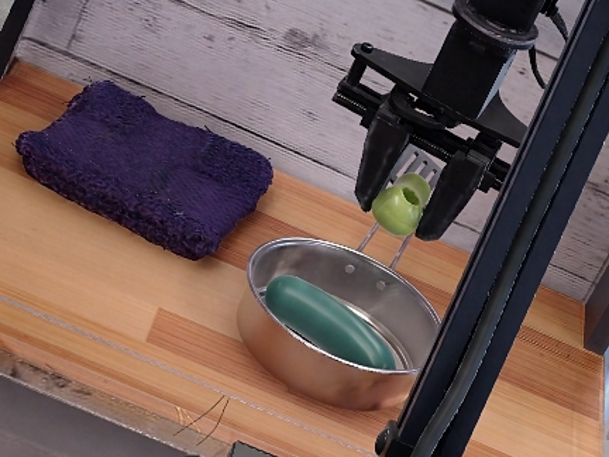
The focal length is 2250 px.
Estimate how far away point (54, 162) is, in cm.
105.5
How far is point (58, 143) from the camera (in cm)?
106.9
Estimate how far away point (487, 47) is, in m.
0.983
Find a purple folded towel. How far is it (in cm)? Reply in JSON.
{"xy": [172, 210], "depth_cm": 105.9}
